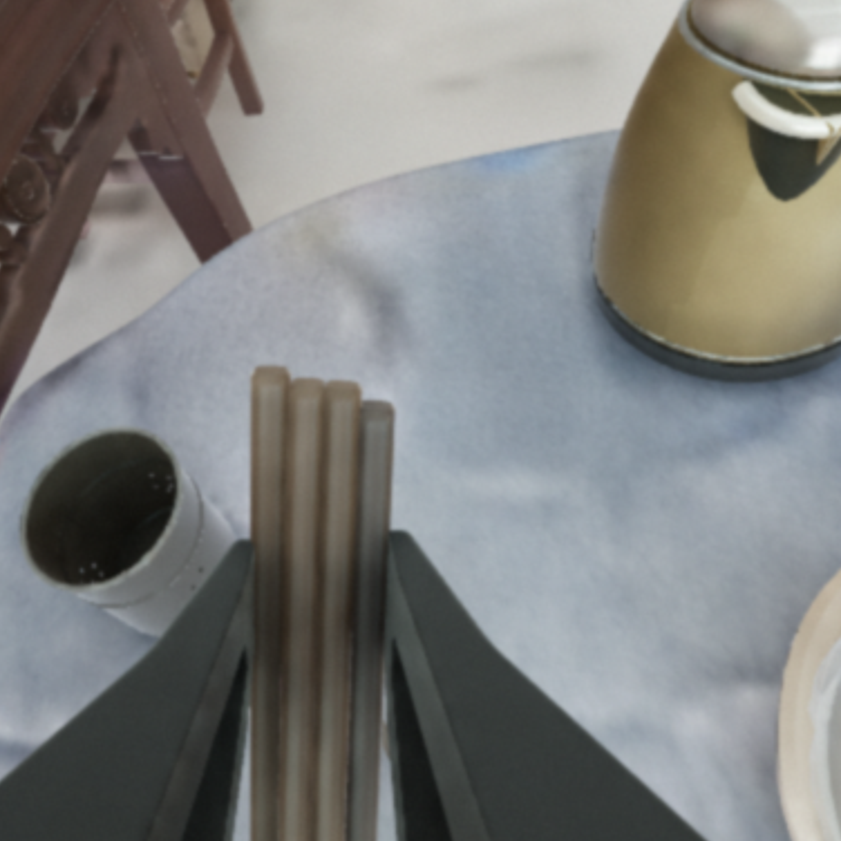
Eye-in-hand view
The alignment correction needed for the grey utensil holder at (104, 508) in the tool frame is 12.8 centimetres left and 19.8 centimetres down.
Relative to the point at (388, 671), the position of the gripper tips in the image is higher.
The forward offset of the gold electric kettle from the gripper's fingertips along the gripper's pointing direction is 22.3 centimetres.
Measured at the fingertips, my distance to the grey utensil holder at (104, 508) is 34.1 centimetres.
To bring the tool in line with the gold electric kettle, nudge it right.
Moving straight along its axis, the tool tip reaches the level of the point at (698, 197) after 25.4 centimetres.
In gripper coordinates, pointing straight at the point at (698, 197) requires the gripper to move down.
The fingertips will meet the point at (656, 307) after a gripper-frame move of 17.8 centimetres right, 9.0 centimetres down and 28.8 centimetres forward.
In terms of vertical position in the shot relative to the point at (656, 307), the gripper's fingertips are further down.
